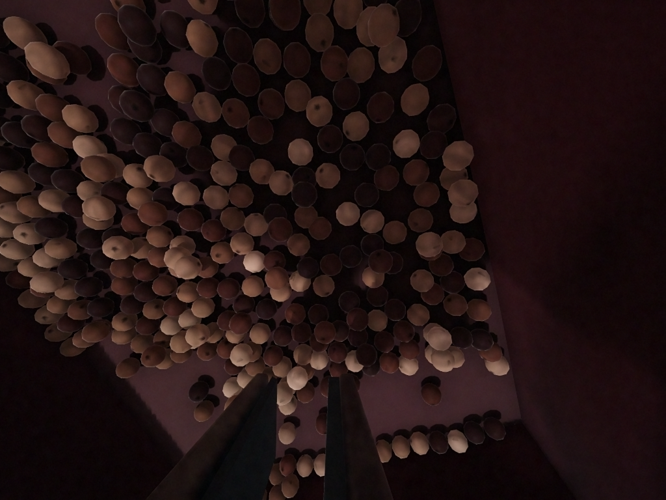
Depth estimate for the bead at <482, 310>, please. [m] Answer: 0.080 m.
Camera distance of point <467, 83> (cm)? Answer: 6.2 cm.
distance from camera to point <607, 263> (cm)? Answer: 4.1 cm.
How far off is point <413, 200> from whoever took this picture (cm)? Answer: 7.9 cm.
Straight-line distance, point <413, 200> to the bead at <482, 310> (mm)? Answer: 45 mm.
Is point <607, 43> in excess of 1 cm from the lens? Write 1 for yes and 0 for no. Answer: 1
